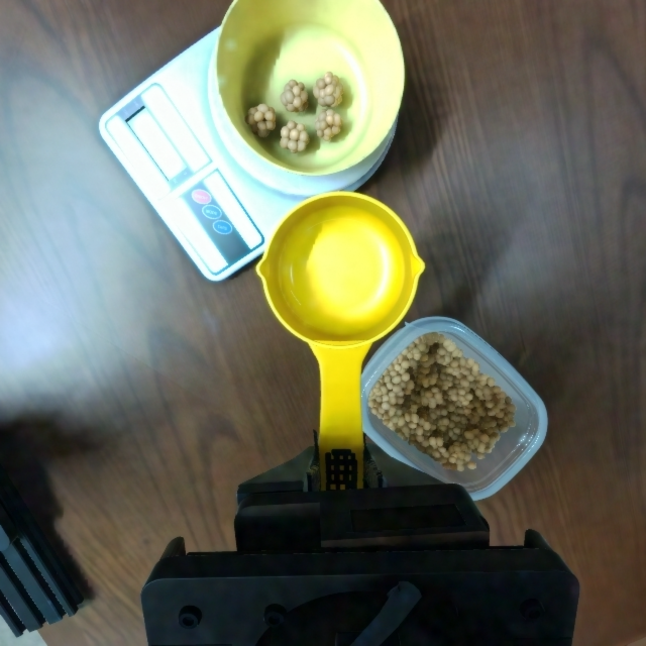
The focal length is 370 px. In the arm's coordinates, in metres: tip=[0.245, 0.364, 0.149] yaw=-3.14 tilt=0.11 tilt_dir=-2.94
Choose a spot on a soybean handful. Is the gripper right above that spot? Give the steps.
Soybean handful: at (426, 339)
Going straight down, the gripper lands at: (314, 360)
Error right in the picture ≈ 0.087 m
Error up in the picture ≈ 0.033 m
Picture right, in the arm's axes = (cos(yaw), sin(yaw)) = (cos(-3.14), sin(-3.14)) = (-1.000, -0.002)
Picture up, in the arm's axes = (-sin(yaw), cos(yaw)) = (0.002, -1.000)
Move = error right · picture right + error up · picture up = 0.087 · (-1.000, -0.002) + 0.033 · (0.002, -1.000) = (-0.087, -0.033) m
New position = tip + move = (0.245, 0.364) + (-0.087, -0.033) = (0.158, 0.331) m
Distance to move = √((-0.087)² + (-0.033)²) = 0.093 m
Lined up (within 0.02 m)? 0.093 ≥ 0.02, so no
